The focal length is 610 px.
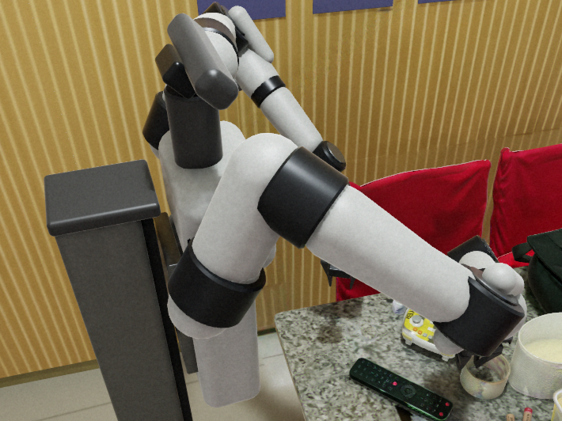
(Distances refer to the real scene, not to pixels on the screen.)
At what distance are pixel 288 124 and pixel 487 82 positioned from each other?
2.977ft

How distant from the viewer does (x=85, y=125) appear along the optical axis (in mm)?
1537

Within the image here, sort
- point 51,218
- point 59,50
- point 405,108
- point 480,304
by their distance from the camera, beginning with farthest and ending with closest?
point 405,108 → point 59,50 → point 51,218 → point 480,304

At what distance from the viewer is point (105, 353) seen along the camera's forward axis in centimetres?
83.5

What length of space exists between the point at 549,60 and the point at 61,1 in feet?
4.243

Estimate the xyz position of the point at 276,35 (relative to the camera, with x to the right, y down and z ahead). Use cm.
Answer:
(-0.9, -41.9, 152.3)

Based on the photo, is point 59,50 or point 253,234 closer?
point 253,234

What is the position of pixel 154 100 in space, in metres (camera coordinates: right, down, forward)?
(-0.175, -0.151, 0.871)

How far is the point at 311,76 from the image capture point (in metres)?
1.608

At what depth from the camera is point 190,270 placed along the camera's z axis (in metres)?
0.645

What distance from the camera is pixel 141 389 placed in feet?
2.954

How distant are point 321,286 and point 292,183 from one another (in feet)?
4.979

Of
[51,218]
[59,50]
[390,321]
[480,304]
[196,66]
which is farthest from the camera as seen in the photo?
[59,50]

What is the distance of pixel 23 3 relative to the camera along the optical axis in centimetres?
135.1

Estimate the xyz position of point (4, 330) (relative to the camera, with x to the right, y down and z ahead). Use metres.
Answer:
(-0.841, 0.367, 1.845)

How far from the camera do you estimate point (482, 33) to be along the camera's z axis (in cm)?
165.7

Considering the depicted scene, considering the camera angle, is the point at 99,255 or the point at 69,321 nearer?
the point at 99,255

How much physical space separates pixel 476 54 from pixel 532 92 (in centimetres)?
25.4

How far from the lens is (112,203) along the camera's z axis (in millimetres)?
723

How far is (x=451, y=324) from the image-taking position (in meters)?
0.609

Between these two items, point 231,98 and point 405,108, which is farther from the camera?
point 405,108

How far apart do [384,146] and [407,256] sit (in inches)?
48.66

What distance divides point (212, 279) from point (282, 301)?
4.775 ft
